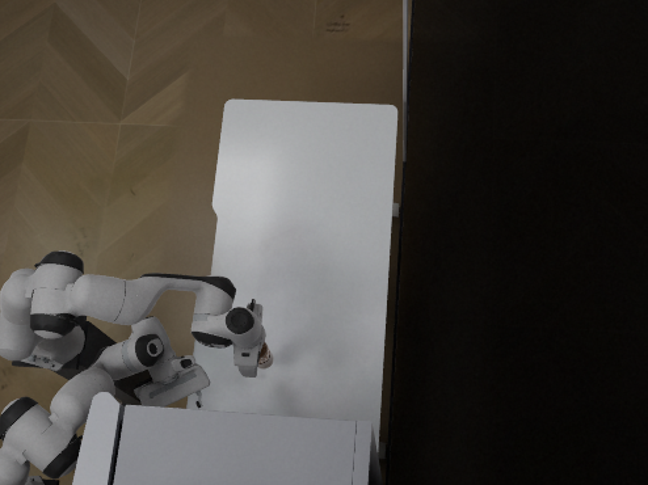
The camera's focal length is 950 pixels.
| the point at x=9, y=477 depth (from camera) | 7.3 feet |
| the fridge near x=101, y=430 camera depth | 6.4 feet |
| the fridge near x=101, y=430 / the point at x=457, y=441 distance | 6.3 feet |
